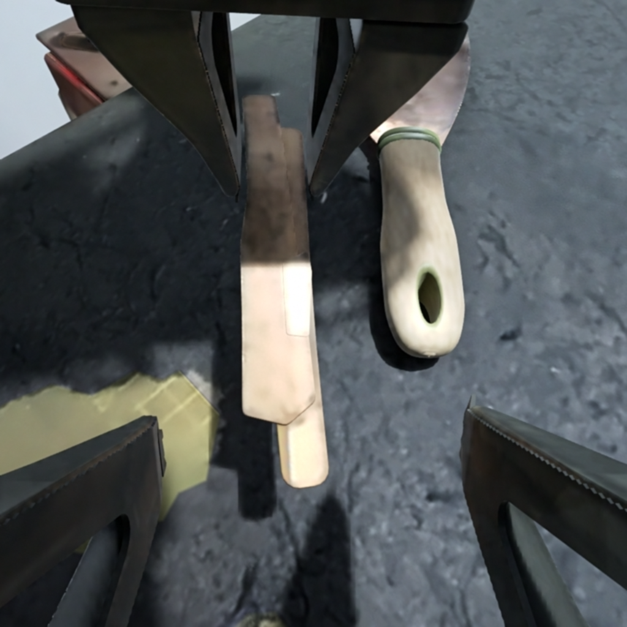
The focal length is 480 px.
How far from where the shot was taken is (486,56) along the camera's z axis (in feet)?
0.830

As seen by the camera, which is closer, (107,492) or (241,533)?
(107,492)

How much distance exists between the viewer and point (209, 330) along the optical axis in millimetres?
178

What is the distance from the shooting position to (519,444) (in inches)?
2.64

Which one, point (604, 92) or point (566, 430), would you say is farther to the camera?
point (604, 92)

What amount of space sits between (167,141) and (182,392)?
12.4 cm

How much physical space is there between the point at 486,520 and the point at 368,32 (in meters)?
0.084

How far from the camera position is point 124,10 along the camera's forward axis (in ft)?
0.249

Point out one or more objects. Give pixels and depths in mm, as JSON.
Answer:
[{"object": "pale wooden stick", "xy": [272, 302], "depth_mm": 131}, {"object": "rusty metal scraper", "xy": [410, 144], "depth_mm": 197}]

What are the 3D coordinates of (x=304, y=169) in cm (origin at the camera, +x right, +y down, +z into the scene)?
(-0.3, -4.7, 15.6)

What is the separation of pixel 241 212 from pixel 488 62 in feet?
0.519

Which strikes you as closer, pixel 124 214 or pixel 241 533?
pixel 241 533

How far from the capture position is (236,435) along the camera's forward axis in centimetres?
16.1

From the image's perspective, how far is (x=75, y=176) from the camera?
21.3 cm

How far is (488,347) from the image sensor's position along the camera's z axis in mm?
176

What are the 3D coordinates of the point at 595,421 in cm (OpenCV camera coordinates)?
(9.6, 3.7, 16.3)

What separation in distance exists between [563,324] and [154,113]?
0.206 metres

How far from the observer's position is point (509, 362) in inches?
6.81
